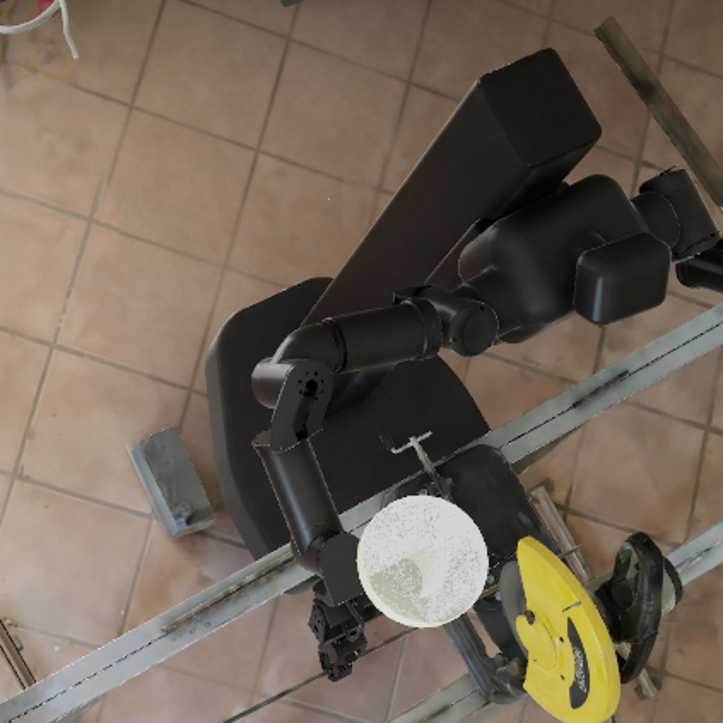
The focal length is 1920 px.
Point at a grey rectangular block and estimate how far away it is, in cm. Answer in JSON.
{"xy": [176, 486], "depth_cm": 411.5}
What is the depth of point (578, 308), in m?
2.904
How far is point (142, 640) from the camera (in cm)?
313.1
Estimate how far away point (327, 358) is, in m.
2.791
